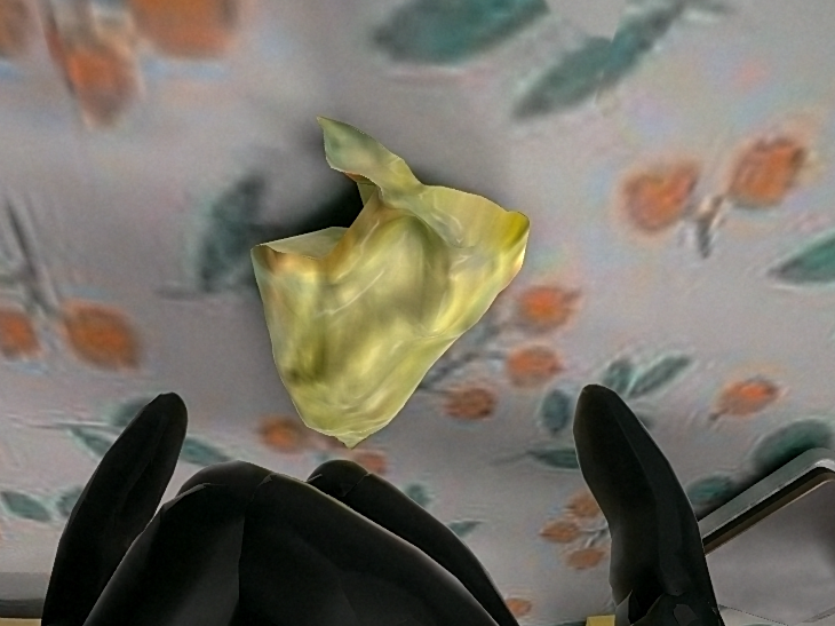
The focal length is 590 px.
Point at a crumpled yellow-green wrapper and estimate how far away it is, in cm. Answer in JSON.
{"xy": [333, 357], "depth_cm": 16.9}
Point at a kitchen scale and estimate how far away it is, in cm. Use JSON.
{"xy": [822, 523], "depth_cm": 25.0}
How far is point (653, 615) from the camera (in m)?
0.100
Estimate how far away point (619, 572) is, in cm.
11.1
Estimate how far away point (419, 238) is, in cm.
15.8
